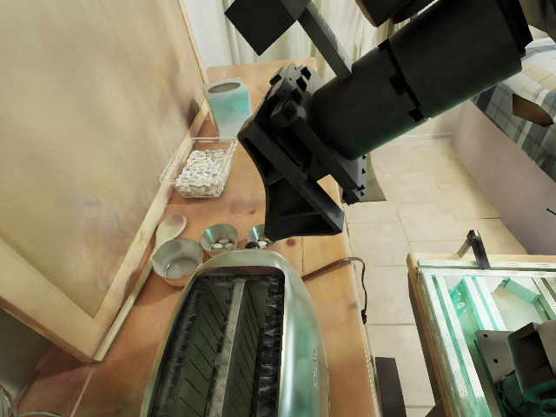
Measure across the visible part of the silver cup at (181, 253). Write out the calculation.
Actual size ≈ 8.2 cm
Opposite edges: (162, 277), (193, 240)
Size in pixels = √((193 − 162)² + (277 − 240)²) = 48 px
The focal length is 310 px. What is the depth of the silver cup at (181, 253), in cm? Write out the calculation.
Depth = focal length × actual size / size in pixels = 310 × 8.2 / 48 = 53.0 cm
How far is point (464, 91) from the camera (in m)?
0.167
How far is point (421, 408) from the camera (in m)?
1.105
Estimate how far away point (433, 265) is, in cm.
63.2
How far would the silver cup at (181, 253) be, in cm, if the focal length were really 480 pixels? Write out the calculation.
Depth = focal length × actual size / size in pixels = 480 × 8.2 / 48 = 82.0 cm
